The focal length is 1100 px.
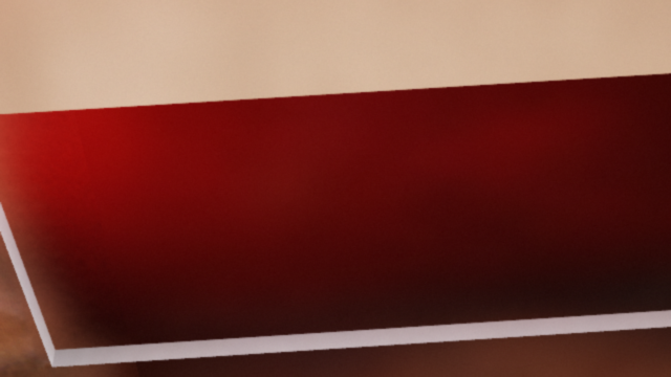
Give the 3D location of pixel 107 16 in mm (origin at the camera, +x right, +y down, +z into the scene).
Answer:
(-213, -161, 1031)

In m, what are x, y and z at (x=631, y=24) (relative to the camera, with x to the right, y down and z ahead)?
(0.287, -0.159, 1.068)

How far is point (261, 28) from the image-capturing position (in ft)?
3.44

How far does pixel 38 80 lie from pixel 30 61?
0.074ft

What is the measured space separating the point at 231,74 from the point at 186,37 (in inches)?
2.39

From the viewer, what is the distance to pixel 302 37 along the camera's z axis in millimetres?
1058

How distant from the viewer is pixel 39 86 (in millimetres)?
1080

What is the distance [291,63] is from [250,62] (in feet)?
0.13

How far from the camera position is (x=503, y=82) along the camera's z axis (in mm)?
1106

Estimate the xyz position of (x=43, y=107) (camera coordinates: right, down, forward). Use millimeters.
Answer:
(-290, -81, 1097)

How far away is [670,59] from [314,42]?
1.169 ft

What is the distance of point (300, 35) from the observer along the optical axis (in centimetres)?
105.6

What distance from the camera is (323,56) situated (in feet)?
3.52

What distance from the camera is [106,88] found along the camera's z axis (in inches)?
42.73

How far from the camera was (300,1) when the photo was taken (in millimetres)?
1031

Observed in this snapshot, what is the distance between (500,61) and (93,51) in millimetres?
396

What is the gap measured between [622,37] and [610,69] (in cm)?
3.9

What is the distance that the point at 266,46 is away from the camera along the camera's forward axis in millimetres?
1063
